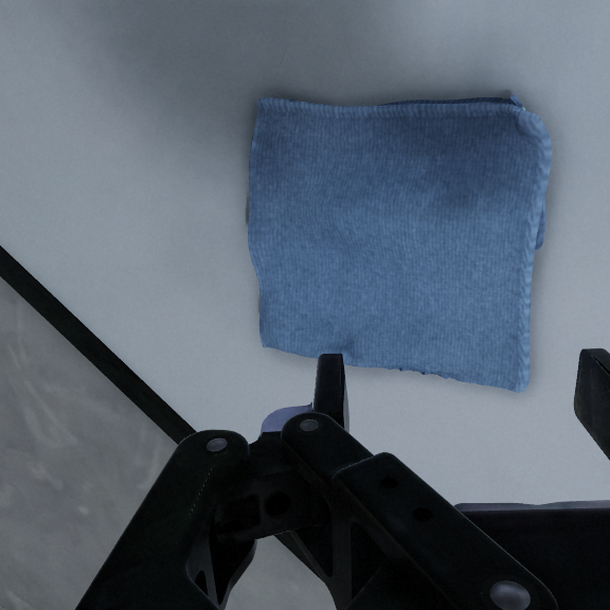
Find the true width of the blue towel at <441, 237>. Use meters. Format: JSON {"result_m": 0.151}
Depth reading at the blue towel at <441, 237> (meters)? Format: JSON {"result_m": 0.271}
